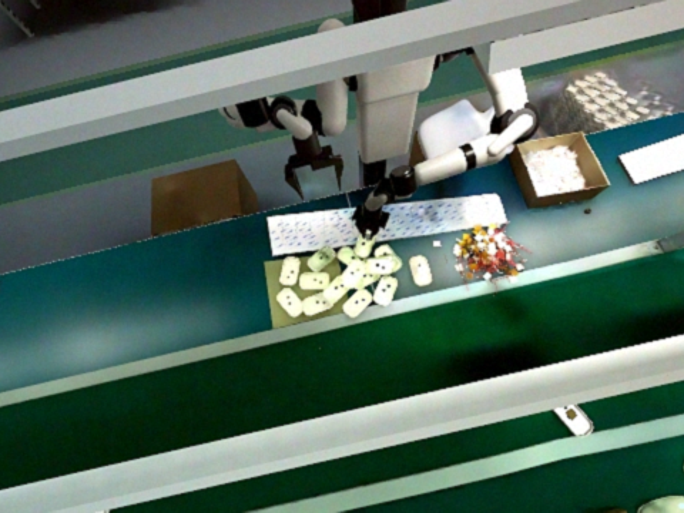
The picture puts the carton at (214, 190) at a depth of 65 inches.
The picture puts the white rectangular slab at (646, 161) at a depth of 42 inches.
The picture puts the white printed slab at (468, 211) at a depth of 42 inches.
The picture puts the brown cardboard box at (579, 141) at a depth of 42 inches.
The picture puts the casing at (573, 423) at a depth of 32 inches.
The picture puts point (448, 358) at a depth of 36 inches.
